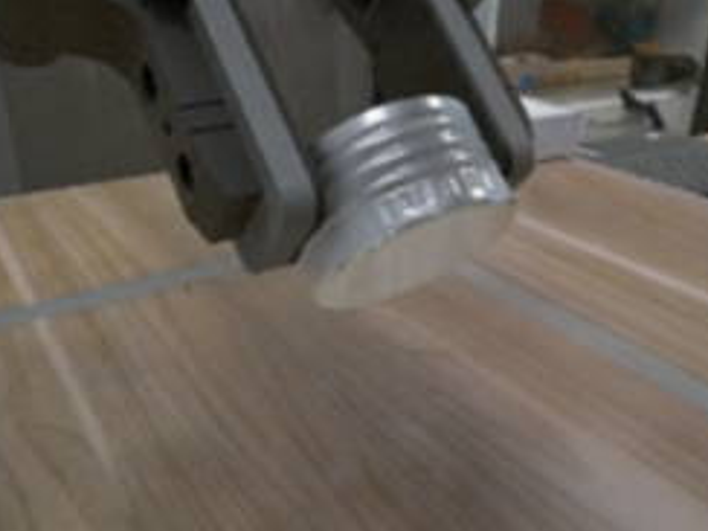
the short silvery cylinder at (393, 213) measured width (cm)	2.9
